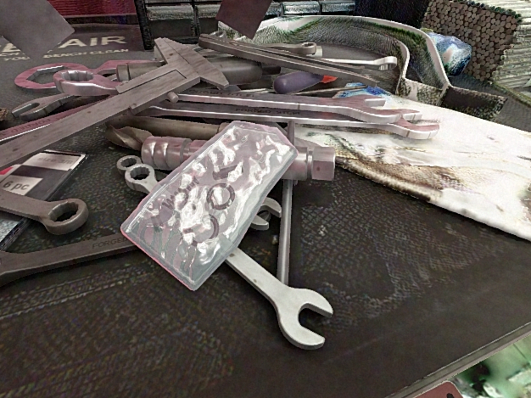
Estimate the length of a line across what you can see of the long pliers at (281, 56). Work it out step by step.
True size ≈ 15.5 cm
Edge pixels: (199, 38), (368, 77)
Size in the image = sqrt((368 - 199)^2 + (77 - 38)^2) = 173 px
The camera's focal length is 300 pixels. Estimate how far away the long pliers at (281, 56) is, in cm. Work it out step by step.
Distance from the camera = focal length * true size / size in the image = 300 * 15.5 / 173 = 26.9 cm
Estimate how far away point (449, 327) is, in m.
0.113
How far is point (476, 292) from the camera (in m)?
0.128
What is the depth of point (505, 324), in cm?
11.0
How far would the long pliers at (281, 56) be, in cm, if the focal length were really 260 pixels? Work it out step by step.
Distance from the camera = focal length * true size / size in the image = 260 * 15.5 / 173 = 23.3 cm
